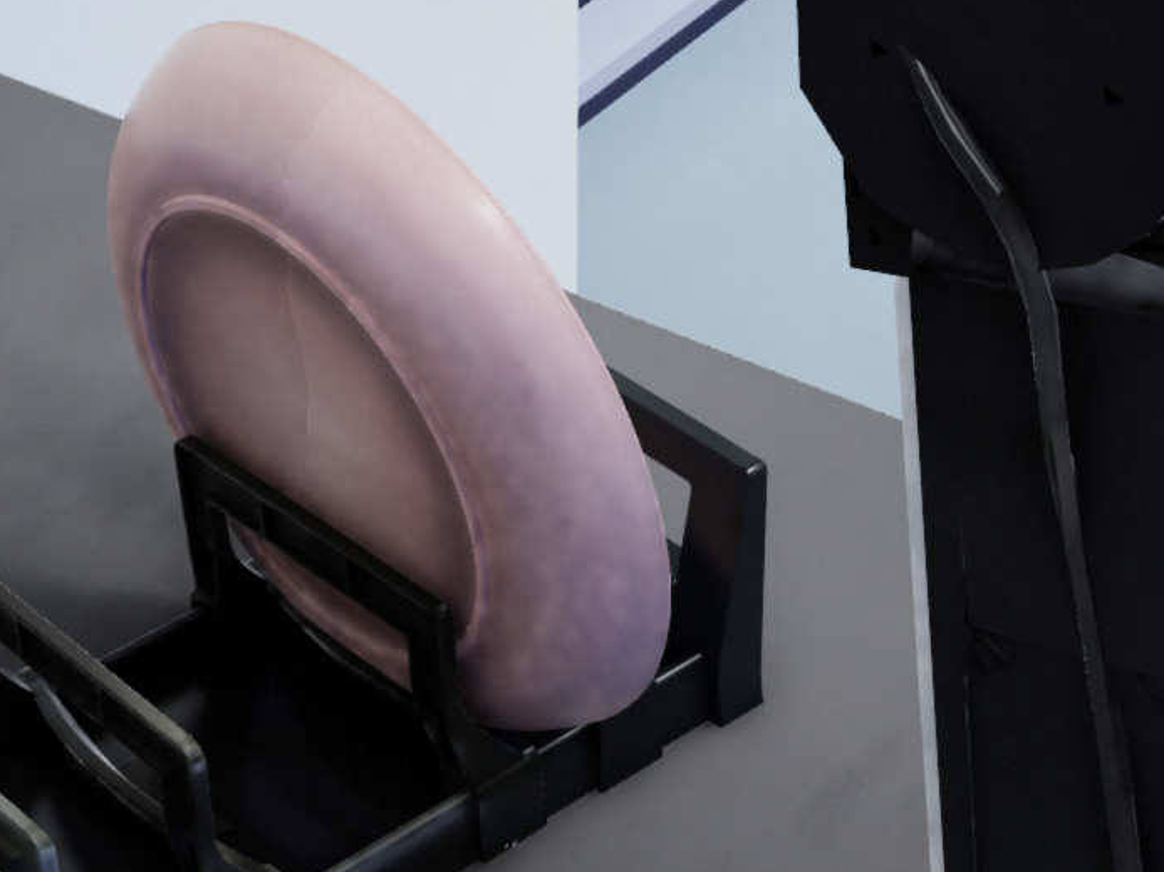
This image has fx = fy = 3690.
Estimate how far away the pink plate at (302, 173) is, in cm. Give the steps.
Physical size ≈ 18.1 cm
Edge pixels: (125, 115), (669, 628)
Size in the image = √((669 − 125)² + (628 − 115)²) = 748 px
Depth = focal length × physical size ÷ size in the image = 3690 × 18.1 ÷ 748 = 89.3 cm
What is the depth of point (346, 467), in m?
0.89
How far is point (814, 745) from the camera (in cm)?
95.4
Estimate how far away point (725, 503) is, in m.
0.93
